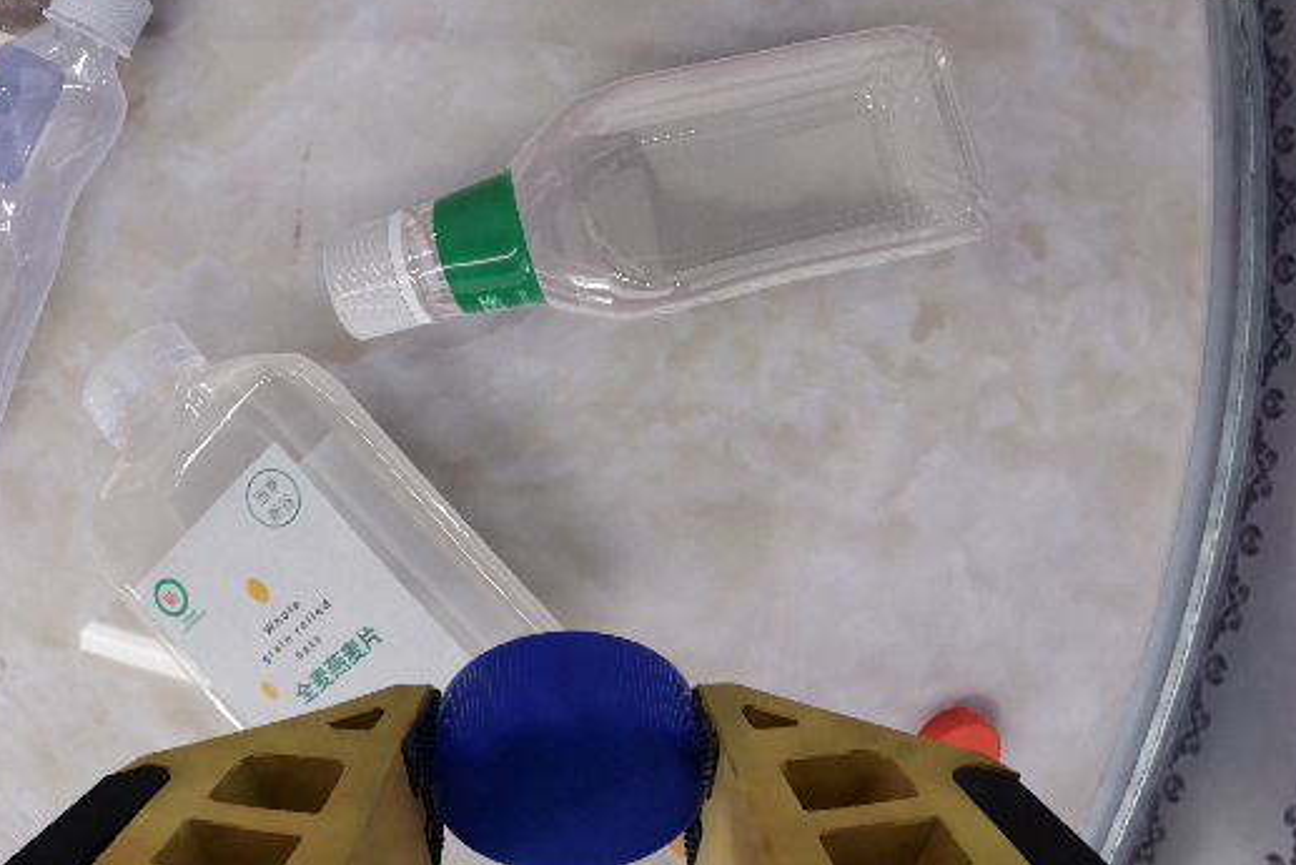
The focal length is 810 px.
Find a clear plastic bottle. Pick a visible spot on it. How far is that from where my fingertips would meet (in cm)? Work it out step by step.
Where the fingertips would meet: at (568, 716), depth: about 9.4 cm
Clear plastic bottle: at (600, 201), depth: about 17.5 cm
Ahead = object depth - fingertip depth = 17.5 - 9.4 = 8.1 cm
Right of the fingertips: about 1.0 cm
Down from the fingertips: about -8.3 cm
Total distance = sqrt(ahead^2 + right^2 + down^2) = sqrt(8.1^2 + 1.0^2 + (-8.3)^2) = 11.6 cm
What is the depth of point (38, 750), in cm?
26.2
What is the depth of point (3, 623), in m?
0.26
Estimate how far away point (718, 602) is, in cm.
23.4
